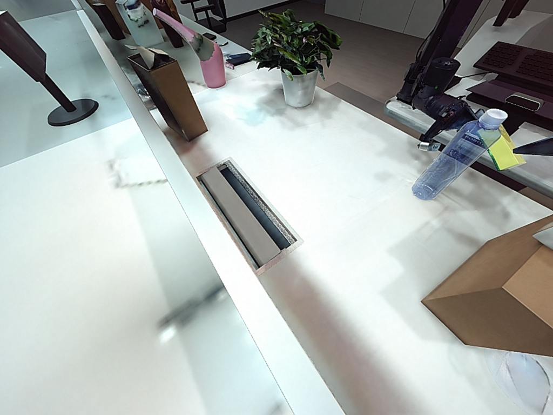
<question>Is the keyboard near x=516, y=67 less than 70 inches away from where the picture was taken? Return JSON.</question>
<answer>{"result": true}</answer>
<question>Depth order question: does the hatch cover near x=213, y=179 come after the potted plant near x=296, y=73 going away from the camera? Return JSON.</question>
<answer>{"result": false}</answer>
<question>Where along the depth axis is the tall carton near x=166, y=97, counting from the camera (inches)? Return JSON.</question>
<answer>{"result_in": 22.9}</answer>
<question>What's the distance from my viewpoint to the point at x=252, y=240 (inches)? Return JSON.</question>
<answer>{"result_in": 19.1}</answer>
<question>So is the point at x=75, y=1 further from the camera than 60 inches, would you say? Return JSON.</question>
<answer>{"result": false}</answer>
<question>The point at x=498, y=321 and the point at x=483, y=95: which is further from the camera? Return JSON.</question>
<answer>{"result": "point at x=483, y=95"}</answer>
